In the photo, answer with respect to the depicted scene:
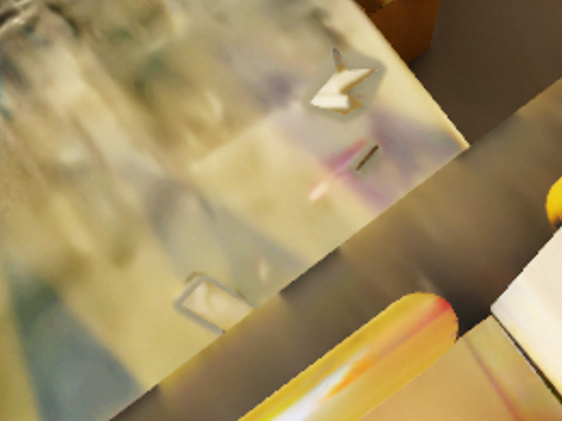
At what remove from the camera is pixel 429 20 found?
3.75 metres

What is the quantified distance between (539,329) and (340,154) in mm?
749

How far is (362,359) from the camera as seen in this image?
274.0 centimetres

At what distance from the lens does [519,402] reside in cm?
280.1

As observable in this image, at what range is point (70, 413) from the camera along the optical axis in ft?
10.51

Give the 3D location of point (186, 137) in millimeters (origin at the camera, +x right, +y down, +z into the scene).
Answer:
(-141, -110, 3255)

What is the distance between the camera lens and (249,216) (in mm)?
3237

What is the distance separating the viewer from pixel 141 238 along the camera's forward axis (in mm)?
3236

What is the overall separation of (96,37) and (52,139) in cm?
16.7

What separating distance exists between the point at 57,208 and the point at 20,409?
0.30 meters

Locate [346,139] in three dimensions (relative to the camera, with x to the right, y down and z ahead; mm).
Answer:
(99, -107, 3250)

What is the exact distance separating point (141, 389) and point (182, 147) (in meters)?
0.37

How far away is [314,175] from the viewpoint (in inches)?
127.69

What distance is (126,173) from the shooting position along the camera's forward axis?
10.661ft
